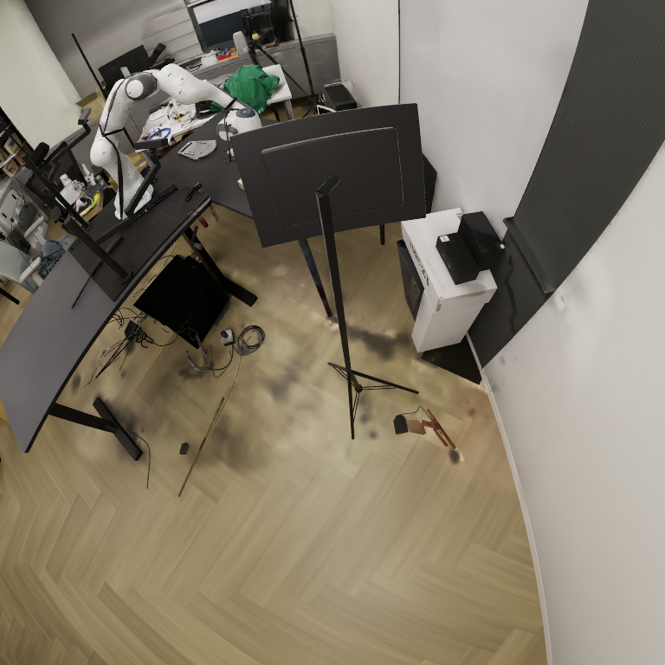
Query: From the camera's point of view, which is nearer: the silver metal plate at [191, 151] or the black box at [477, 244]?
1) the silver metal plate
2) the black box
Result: 2) the black box
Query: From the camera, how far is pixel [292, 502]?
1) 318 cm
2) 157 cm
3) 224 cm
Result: 2) 157 cm
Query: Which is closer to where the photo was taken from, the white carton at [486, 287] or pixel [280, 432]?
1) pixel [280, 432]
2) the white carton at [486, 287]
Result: 2) the white carton at [486, 287]
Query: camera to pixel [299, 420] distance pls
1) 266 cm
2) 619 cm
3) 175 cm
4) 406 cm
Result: 3) 175 cm
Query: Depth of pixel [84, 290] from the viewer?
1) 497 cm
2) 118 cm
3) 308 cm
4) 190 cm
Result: 2) 118 cm
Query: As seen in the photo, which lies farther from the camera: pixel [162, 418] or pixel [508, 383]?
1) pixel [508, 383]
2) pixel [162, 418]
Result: 2) pixel [162, 418]
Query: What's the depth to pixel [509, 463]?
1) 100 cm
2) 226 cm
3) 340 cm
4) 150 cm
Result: 4) 150 cm
